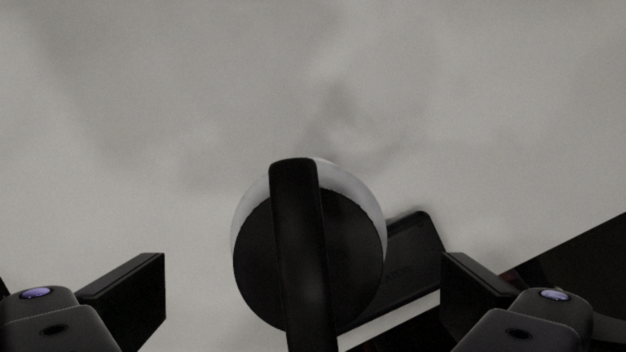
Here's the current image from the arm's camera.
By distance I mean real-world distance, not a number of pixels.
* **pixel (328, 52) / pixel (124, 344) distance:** 358 millimetres
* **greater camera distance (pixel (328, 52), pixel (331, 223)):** Pixel (328, 52)
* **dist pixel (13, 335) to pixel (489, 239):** 435 millimetres
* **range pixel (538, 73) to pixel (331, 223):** 355 millimetres
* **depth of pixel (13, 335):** 47 millimetres
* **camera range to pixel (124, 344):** 90 millimetres
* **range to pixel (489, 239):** 411 millimetres
